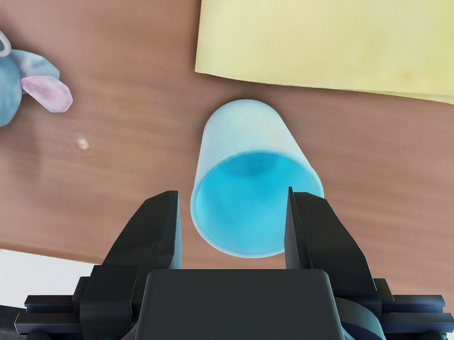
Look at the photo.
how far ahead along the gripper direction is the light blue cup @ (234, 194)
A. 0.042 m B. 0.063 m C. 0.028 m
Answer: B. 0.063 m
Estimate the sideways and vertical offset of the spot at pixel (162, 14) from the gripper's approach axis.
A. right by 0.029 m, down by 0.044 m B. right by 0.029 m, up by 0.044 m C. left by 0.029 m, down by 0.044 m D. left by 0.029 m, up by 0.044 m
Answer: D. left by 0.029 m, up by 0.044 m
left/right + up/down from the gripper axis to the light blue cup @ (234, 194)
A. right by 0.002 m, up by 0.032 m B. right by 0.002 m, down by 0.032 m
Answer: B. right by 0.002 m, down by 0.032 m
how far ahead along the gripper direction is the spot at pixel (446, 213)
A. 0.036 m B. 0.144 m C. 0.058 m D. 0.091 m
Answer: D. 0.091 m
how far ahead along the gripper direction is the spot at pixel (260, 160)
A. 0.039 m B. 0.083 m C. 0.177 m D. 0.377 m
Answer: B. 0.083 m
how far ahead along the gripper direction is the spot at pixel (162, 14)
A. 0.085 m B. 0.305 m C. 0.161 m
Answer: A. 0.085 m
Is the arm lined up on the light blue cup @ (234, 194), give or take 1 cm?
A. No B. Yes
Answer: A. No
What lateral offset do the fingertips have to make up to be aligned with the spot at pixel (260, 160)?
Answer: right by 0.015 m
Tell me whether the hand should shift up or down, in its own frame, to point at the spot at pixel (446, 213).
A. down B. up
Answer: A. down
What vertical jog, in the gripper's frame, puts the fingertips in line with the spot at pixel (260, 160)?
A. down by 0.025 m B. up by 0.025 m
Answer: A. down by 0.025 m
